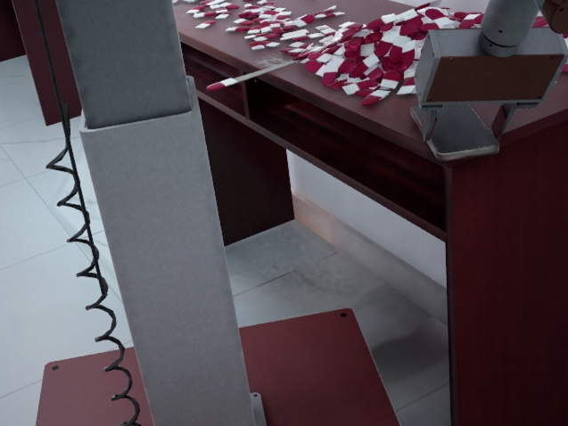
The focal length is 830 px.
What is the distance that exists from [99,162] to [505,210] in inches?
22.70

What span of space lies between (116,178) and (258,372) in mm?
568

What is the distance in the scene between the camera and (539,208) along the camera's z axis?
4.009 ft

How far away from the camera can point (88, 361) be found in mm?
1494

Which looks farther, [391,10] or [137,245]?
[391,10]

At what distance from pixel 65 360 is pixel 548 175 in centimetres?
89.6

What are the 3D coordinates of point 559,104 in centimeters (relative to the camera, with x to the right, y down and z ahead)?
(38.2, -15.1, 117.4)

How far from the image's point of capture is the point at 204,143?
97.5 centimetres

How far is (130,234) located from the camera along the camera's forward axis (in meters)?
1.005

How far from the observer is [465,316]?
1226 mm

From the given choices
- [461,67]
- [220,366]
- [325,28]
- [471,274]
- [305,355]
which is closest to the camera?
[461,67]

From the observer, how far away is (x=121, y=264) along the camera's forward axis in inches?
40.25

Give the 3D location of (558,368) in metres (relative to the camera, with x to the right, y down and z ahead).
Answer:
(0.453, 0.257, 1.398)

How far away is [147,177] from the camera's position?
0.973 meters

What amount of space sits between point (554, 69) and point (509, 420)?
65.9 centimetres

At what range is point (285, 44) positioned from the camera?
157.3 cm

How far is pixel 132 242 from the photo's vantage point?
1.010 metres

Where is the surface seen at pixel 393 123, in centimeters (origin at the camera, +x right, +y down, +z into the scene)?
(15.5, -12.7, 118.7)

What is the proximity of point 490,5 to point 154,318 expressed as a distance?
55.5 centimetres

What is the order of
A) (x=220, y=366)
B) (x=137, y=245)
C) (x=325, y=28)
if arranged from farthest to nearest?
(x=325, y=28) > (x=220, y=366) > (x=137, y=245)

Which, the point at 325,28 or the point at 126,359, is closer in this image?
the point at 126,359

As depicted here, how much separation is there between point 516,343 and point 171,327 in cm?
56.3

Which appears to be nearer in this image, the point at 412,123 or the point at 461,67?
the point at 461,67
